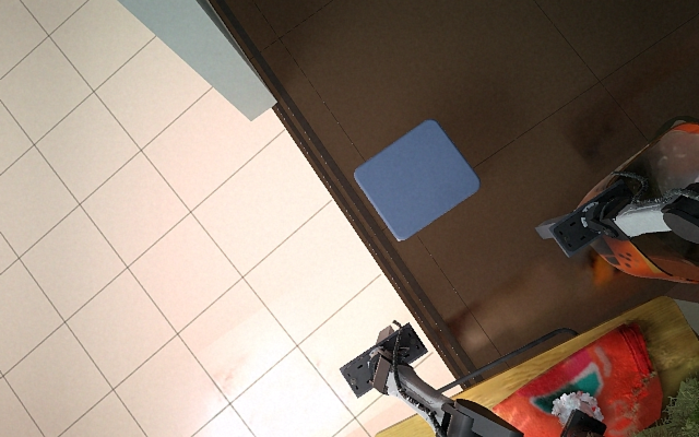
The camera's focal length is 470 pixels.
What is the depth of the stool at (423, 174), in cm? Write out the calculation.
Physical size ≈ 29.8 cm
Opposite edges: (374, 208), (458, 150)
Size in the image = √((458 - 374)² + (208 - 150)²) = 102 px
Distance from the camera = focal length × physical size / size in the image = 470 × 29.8 / 102 = 137.3 cm
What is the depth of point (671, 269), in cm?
146.2
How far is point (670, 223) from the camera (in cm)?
77.0
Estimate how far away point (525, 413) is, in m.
1.110
